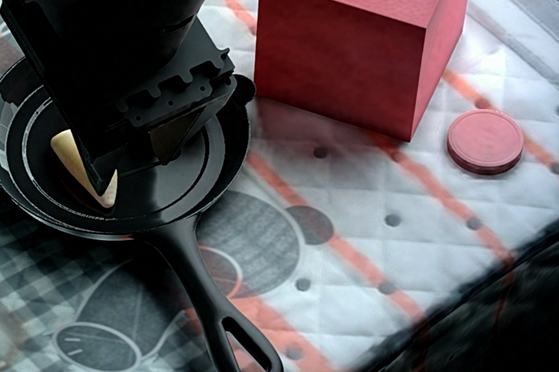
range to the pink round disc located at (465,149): 4.2 feet
